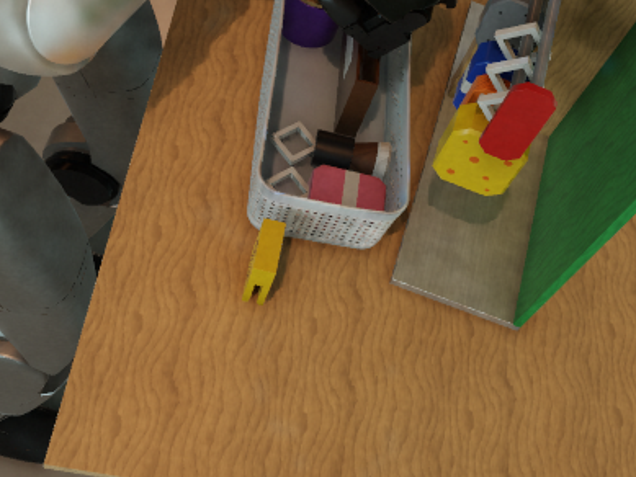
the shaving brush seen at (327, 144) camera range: 0.633 m
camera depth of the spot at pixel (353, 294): 0.614 m
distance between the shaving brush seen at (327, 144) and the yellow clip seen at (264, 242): 0.103 m
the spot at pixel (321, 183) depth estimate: 0.623 m
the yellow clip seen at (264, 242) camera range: 0.565 m
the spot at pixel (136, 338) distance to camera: 0.568 m
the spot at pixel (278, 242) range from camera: 0.567 m
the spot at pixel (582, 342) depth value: 0.636 m
